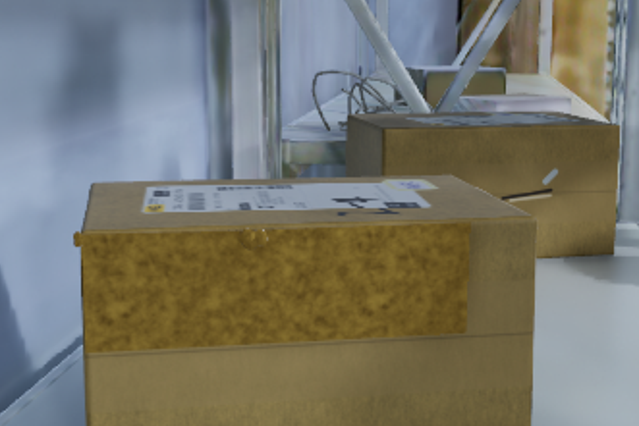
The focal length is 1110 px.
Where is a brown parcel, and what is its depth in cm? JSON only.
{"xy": [435, 278], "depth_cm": 47.1}
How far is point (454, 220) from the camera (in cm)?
47.2
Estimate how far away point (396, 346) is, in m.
0.475
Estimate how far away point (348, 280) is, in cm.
46.3
